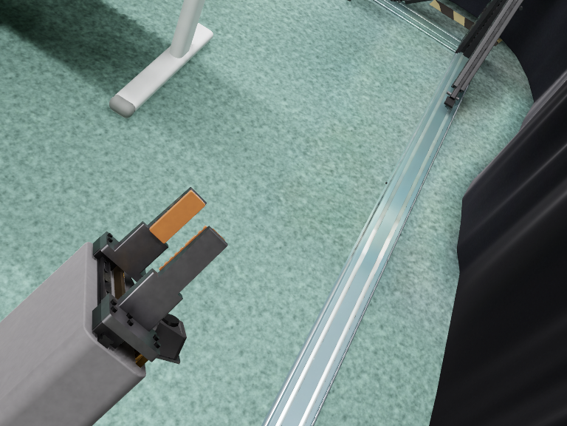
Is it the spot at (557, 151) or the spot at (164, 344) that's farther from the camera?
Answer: Checking the spot at (557, 151) against the spot at (164, 344), the farther from the camera turns out to be the spot at (557, 151).
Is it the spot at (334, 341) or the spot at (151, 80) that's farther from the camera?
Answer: Checking the spot at (334, 341) against the spot at (151, 80), the farther from the camera turns out to be the spot at (151, 80).
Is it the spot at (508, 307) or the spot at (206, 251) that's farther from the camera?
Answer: Checking the spot at (508, 307) against the spot at (206, 251), the farther from the camera turns out to be the spot at (508, 307).
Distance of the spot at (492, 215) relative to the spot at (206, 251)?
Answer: The vector from the spot at (206, 251) to the spot at (492, 215) has a length of 1.35 m.
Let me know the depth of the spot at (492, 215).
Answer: The camera sees the spot at (492, 215) at a depth of 1.60 m.
